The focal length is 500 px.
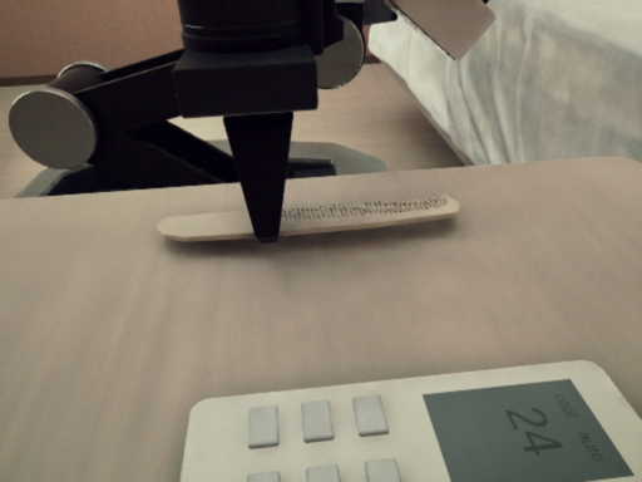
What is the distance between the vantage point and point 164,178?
0.742m

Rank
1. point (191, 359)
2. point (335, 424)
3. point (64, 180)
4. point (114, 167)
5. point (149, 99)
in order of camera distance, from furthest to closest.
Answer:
point (64, 180) > point (114, 167) > point (149, 99) > point (191, 359) > point (335, 424)

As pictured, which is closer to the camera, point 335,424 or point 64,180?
point 335,424

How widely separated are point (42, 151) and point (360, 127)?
1.267 metres

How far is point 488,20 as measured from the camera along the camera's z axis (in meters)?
0.205

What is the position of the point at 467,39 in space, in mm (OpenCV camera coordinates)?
(61, -83, 208)

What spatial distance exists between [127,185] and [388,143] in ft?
3.058

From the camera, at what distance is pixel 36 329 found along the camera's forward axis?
0.718ft

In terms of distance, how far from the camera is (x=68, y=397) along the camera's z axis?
18.6cm

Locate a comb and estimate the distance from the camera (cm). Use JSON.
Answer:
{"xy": [357, 222], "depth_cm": 26.2}

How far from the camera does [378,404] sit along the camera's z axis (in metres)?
0.153

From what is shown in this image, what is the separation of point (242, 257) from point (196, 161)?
2.022ft

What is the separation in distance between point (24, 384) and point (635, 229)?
0.298 meters

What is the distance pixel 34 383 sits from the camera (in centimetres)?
19.3

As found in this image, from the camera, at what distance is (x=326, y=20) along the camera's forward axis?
20.6 cm

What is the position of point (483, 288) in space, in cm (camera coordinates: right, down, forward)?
(7.5, 2.2, 23.1)

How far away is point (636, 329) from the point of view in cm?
20.5

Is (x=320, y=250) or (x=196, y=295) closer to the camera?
(x=196, y=295)
